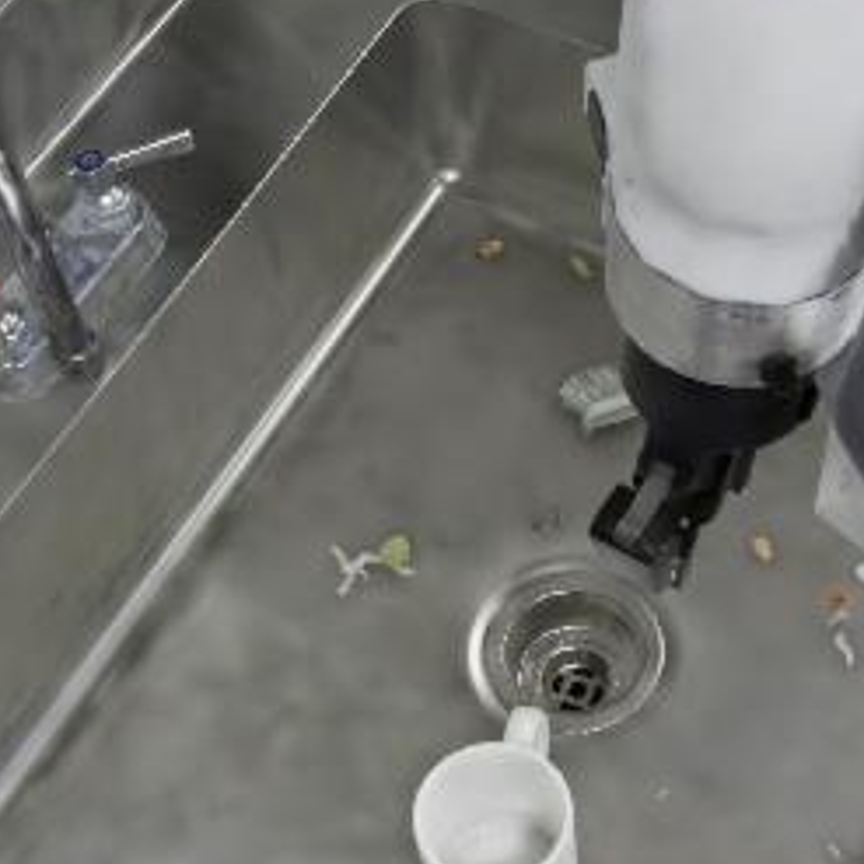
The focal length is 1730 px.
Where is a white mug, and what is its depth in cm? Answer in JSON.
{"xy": [519, 841], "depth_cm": 99.9}
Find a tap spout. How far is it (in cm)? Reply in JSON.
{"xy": [33, 253], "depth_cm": 70.0}
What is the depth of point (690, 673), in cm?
106.2
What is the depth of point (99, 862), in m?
1.001
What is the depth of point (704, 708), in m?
1.049
